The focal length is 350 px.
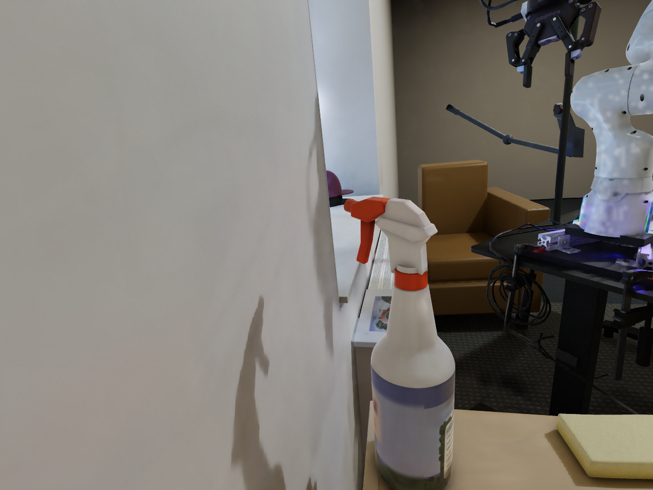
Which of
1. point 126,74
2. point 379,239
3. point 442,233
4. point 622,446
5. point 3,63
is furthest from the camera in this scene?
point 442,233

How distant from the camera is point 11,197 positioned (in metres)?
0.139

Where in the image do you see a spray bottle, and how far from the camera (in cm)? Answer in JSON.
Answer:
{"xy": [411, 430], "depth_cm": 34.0}

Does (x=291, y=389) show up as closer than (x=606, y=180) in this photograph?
Yes

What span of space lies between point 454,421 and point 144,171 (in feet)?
1.538

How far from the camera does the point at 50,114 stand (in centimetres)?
15.5

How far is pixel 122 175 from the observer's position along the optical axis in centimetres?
19.3

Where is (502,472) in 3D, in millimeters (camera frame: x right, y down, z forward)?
(197, 255, 389)

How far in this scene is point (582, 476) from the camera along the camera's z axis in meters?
0.377

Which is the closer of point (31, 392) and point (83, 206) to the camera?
point (31, 392)

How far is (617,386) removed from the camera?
146.3 cm

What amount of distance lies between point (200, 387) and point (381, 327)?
0.716 m

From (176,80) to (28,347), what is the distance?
0.185 m

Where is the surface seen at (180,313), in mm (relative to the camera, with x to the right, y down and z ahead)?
(-100, 47, 238)

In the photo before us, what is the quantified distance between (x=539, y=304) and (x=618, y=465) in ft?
5.469

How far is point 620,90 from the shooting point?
0.777 m

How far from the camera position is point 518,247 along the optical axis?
2.985ft

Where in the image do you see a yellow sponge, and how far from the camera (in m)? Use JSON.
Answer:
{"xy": [616, 443], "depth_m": 0.385}

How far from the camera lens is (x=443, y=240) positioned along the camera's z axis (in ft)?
7.034
